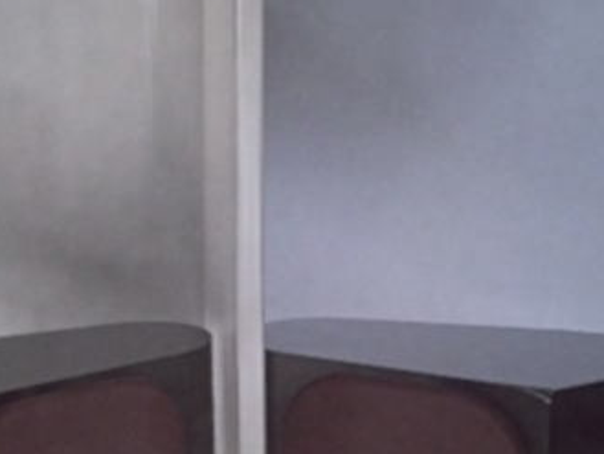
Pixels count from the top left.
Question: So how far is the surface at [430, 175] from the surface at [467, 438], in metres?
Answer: 0.154

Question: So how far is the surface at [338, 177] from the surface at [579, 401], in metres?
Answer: 0.152

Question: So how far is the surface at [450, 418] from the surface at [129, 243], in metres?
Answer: 0.093

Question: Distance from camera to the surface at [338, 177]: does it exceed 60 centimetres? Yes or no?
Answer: no

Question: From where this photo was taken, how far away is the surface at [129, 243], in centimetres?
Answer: 20.4

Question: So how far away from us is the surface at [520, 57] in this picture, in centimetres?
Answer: 27.0

